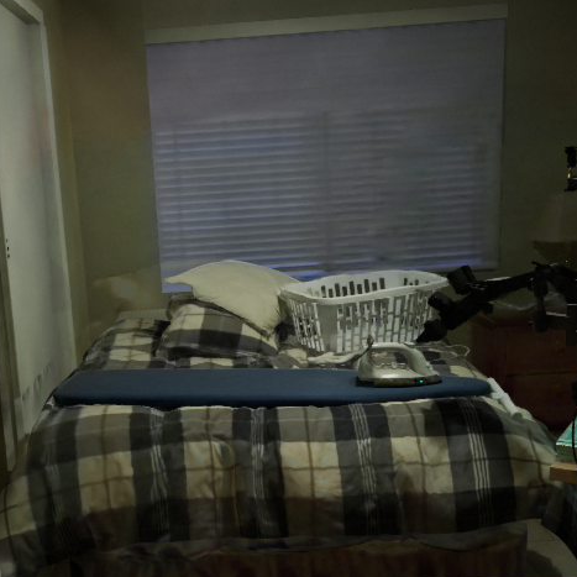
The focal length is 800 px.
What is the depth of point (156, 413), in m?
2.411
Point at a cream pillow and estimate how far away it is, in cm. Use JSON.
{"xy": [246, 293], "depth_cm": 314.0}
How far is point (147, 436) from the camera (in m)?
2.297
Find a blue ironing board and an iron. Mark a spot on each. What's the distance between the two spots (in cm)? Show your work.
Blue ironing board: at (261, 387), depth ≈ 248.9 cm
Iron: at (371, 371), depth ≈ 244.1 cm
Gap across the image ≈ 33.2 cm
Depth gap = 248.9 - 244.1 = 4.8 cm
Straight-line distance = sqrt(gap across the image^2 + depth gap^2) = sqrt(33.2^2 + 4.8^2) = 33.5 cm
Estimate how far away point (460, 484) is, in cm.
215.3
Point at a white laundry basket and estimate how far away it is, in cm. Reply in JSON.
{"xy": [326, 311], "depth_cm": 292.1}
